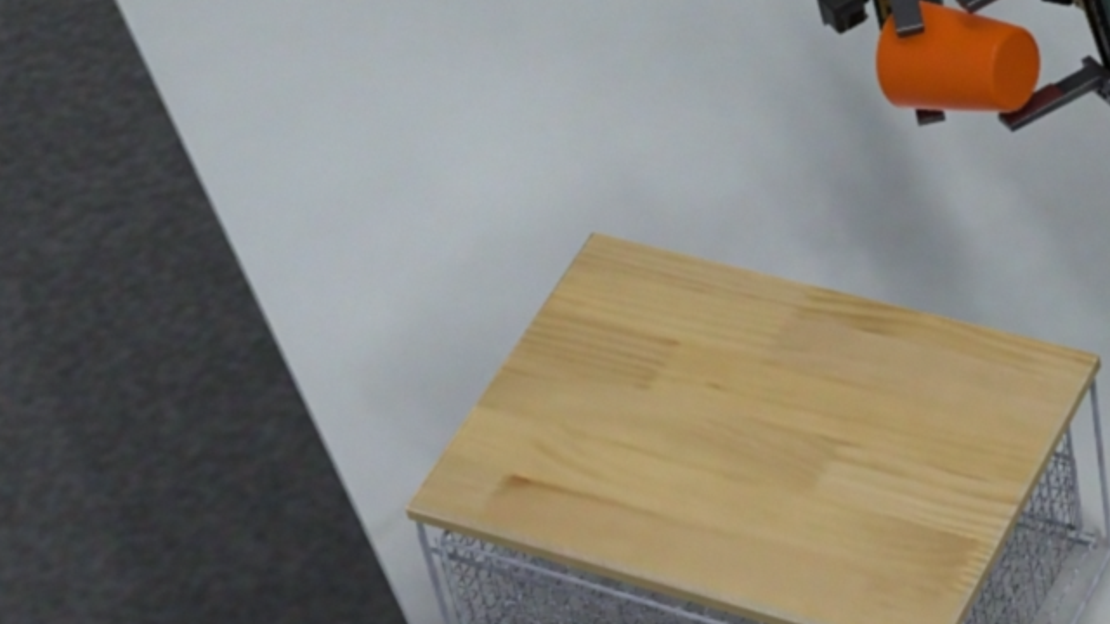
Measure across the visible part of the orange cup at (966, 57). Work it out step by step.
Physical size ≈ 10.3 cm
Edges: (876, 52), (1040, 62)
Size in the image = sqrt((1040 - 876)^2 + (62 - 52)^2) = 164 px
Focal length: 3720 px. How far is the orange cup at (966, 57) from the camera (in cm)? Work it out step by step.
Depth = focal length * physical size / size in the image = 3720 * 10.3 / 164 = 233.6 cm
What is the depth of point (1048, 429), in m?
2.289
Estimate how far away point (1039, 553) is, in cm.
237.1
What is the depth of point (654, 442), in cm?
234.5
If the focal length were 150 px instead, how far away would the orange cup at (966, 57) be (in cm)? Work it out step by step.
Depth = focal length * physical size / size in the image = 150 * 10.3 / 164 = 9.4 cm
